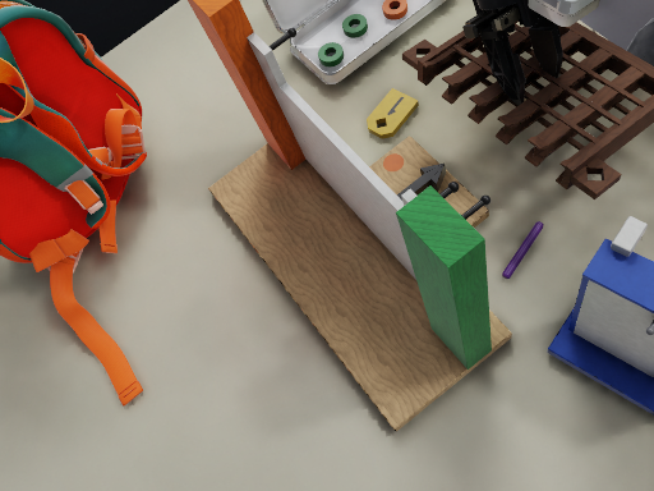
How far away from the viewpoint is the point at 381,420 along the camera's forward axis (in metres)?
0.609

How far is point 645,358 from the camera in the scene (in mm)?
534

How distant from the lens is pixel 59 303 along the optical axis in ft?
2.304

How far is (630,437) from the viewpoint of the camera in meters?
0.555

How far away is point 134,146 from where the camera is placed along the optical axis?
74.3 cm

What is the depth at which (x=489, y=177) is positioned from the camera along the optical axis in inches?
27.02

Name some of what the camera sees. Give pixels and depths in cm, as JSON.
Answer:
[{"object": "brown lattice panel", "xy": [625, 83], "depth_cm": 59.2}, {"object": "stand", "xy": [351, 251], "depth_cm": 67.1}, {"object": "orange ring", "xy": [387, 8], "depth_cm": 79.6}, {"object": "dowel", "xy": [515, 257], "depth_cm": 63.5}, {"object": "green ring", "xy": [351, 31], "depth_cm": 79.3}, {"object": "tag", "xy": [400, 102], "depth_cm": 74.1}]

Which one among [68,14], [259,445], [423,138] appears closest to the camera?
[259,445]

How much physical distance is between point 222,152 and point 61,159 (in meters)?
0.187

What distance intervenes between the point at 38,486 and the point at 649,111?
2.176 feet

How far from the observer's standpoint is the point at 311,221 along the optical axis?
2.286 ft

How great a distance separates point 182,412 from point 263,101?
1.020 feet

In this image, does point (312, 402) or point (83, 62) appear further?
point (83, 62)

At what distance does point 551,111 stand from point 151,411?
18.53 inches

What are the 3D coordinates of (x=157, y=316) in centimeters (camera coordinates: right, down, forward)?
(-17.9, 7.5, 70.9)

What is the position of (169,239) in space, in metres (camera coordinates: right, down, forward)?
(-0.176, -0.006, 0.747)

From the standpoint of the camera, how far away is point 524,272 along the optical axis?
0.635 meters

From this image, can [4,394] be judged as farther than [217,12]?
Yes
